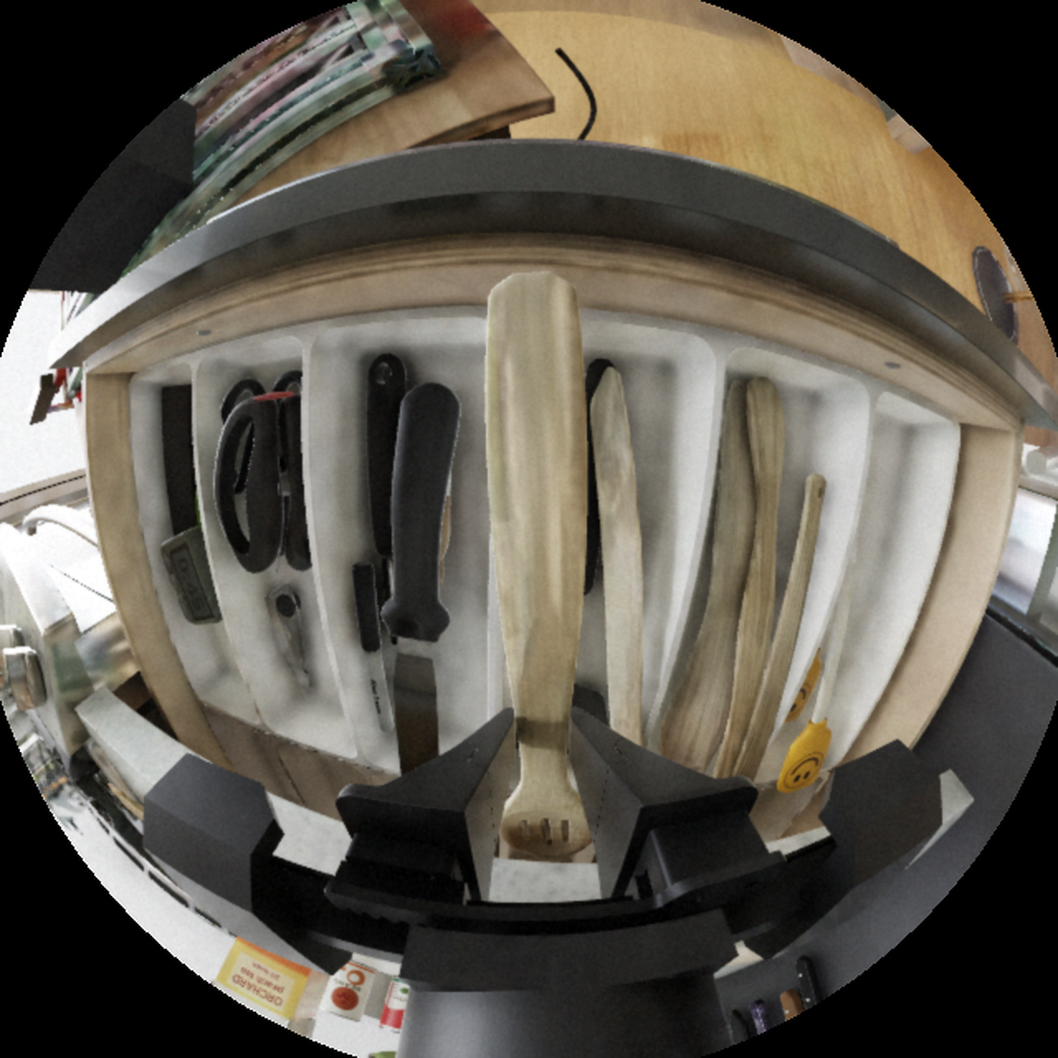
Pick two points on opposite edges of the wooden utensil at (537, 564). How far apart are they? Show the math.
Physical size ≈ 2.2 cm
Endpoints: (494, 565), (584, 564)
Size in the image = √((584 - 494)² + (565 - 564)²) = 90 px
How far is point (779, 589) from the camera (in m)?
0.205
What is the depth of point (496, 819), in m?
0.087
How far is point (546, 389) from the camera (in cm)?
7.8
